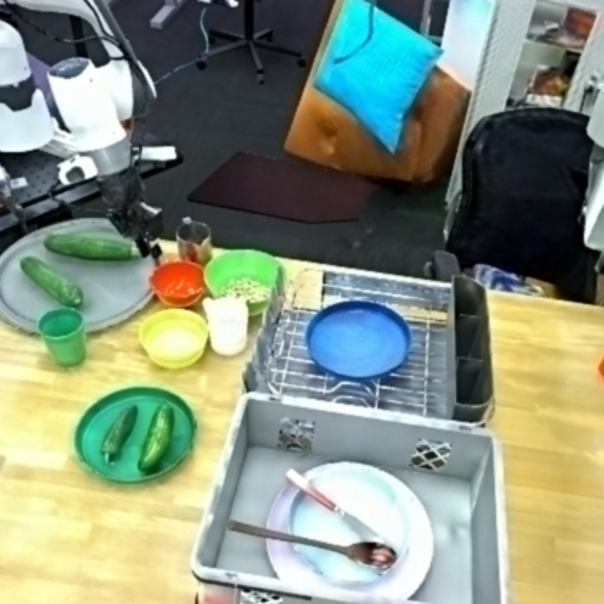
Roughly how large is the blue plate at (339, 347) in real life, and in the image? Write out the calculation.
Real size ≈ 18.8 cm
Edge pixels: (304, 340), (412, 340)
Size in the image = 412 - 304 = 108 px
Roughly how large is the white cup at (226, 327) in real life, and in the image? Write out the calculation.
Real size ≈ 10.7 cm
Edge pixels: (224, 297), (229, 355)
Size in the image = √((229 - 224)² + (355 - 297)²) = 58 px
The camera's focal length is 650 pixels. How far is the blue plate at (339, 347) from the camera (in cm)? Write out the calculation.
Distance from the camera = focal length × real size / size in the image = 650 × 18.8 / 108 = 113.1 cm
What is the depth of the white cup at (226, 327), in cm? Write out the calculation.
Distance from the camera = focal length × real size / size in the image = 650 × 10.7 / 58 = 119.9 cm
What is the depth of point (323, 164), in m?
3.102
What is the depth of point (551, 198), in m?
1.677
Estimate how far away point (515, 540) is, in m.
1.001
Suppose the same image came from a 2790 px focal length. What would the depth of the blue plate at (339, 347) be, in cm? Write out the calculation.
Distance from the camera = focal length × real size / size in the image = 2790 × 18.8 / 108 = 485.7 cm
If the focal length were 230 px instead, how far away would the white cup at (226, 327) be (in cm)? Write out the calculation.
Distance from the camera = focal length × real size / size in the image = 230 × 10.7 / 58 = 42.4 cm
